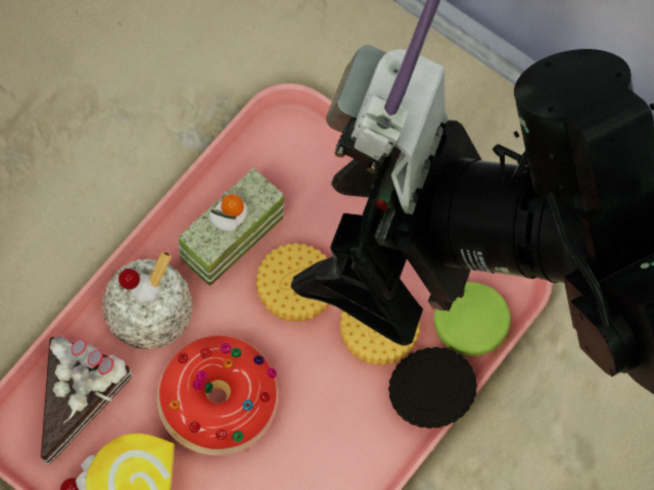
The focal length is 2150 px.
What distance separates the black round cookie at (431,399) from the camera? (in feet) Answer in JSON.

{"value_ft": 4.1}

Distance of the green cake at (247,208) from the lens? (in feet) Answer in JSON.

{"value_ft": 4.1}

Tell me the distance between the camera and the round red pastry at (176,397). (in feet) Answer in JSON.

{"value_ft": 4.0}

